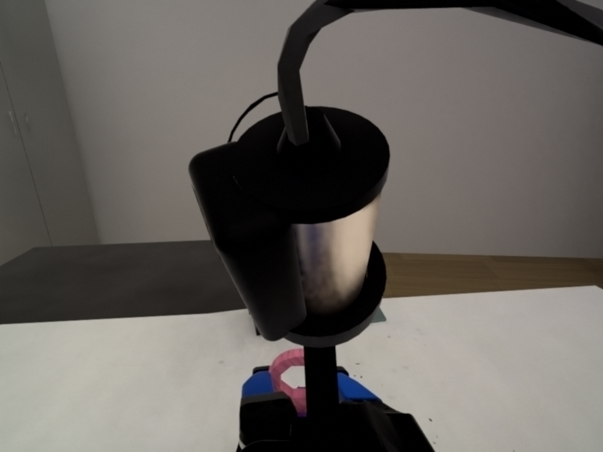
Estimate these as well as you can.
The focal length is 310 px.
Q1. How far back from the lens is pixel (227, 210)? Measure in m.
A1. 0.052m

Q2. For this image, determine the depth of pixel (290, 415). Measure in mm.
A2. 108mm

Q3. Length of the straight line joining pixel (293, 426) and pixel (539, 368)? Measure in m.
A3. 0.465m

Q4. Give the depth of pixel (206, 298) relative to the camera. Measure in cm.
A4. 69.1cm

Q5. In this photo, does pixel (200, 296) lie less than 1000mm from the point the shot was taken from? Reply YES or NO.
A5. YES

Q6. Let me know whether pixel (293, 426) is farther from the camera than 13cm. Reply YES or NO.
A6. NO

